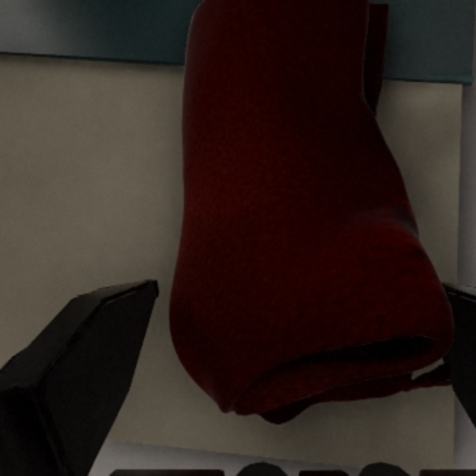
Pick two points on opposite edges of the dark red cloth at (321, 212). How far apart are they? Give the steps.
Physical size ≈ 7.2 cm
Edge pixels: (182, 212), (413, 212)
Size in pixels = 413 - 182 = 231 px
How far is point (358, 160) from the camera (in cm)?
10.3
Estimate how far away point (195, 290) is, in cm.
10.5
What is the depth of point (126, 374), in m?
0.09
